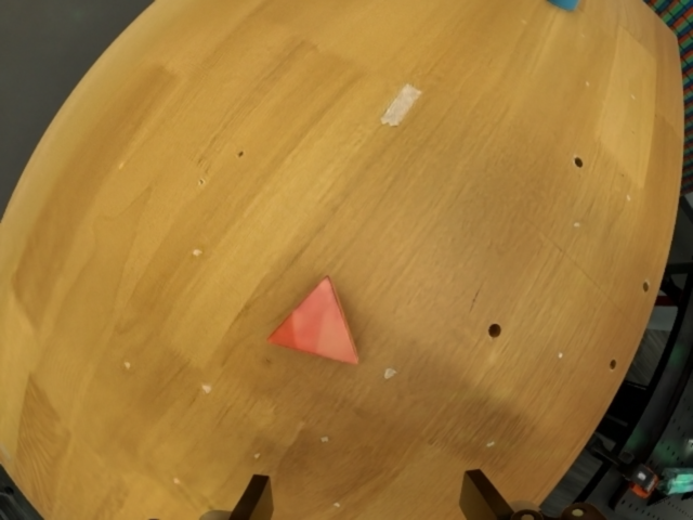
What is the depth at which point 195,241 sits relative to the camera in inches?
7.73

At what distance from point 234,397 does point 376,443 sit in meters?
0.10

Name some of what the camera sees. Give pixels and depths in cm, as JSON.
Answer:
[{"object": "red block", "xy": [322, 323], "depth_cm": 15.3}]

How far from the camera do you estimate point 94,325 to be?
0.19 metres

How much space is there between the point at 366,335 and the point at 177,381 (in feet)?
0.45

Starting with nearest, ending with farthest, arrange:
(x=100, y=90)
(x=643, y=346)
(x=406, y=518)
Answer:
(x=406, y=518), (x=100, y=90), (x=643, y=346)

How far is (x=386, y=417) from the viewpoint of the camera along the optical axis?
0.615ft

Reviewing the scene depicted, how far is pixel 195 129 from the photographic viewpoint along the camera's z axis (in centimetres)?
20.4

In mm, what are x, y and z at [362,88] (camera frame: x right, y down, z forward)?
(11, -125, 207)

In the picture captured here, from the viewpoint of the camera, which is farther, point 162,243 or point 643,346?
point 643,346

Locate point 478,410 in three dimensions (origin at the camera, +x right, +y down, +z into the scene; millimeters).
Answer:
(91, 103, 188)

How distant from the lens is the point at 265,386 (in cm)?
18.9

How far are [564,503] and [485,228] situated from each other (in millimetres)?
1524

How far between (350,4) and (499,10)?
0.496 ft

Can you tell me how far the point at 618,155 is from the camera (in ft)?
0.68

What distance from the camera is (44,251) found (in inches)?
7.67

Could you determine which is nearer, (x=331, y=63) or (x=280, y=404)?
(x=280, y=404)

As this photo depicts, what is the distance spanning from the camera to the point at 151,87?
0.21m
